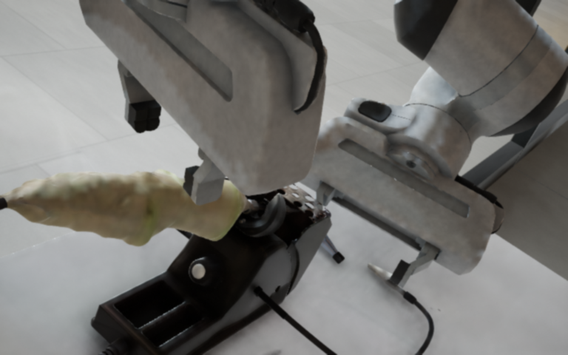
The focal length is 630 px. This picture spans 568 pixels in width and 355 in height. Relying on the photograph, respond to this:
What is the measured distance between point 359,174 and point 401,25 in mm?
146

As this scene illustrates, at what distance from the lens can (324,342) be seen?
20.27 inches

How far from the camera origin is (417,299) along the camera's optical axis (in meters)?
0.61

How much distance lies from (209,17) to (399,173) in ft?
1.23

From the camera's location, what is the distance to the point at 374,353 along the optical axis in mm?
524

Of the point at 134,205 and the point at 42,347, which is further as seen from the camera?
the point at 42,347

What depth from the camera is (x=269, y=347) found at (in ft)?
1.61

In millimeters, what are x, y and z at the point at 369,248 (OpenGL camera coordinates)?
(89, -74, -658)

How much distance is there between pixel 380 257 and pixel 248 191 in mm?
382

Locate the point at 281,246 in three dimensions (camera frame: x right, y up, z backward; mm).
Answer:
(-2, -52, -468)

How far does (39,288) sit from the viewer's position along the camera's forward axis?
0.46 metres

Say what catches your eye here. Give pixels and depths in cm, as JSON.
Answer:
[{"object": "pale lumpy handle", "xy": [124, 205], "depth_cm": 35.7}]

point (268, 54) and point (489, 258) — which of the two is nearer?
point (268, 54)

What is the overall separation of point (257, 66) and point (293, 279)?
295 millimetres

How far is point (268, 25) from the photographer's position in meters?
0.27

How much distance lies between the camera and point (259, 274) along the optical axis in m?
0.46

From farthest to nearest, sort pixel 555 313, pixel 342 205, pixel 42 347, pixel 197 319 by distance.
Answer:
pixel 555 313 > pixel 342 205 > pixel 197 319 > pixel 42 347

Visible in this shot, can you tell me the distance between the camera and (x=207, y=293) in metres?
0.46
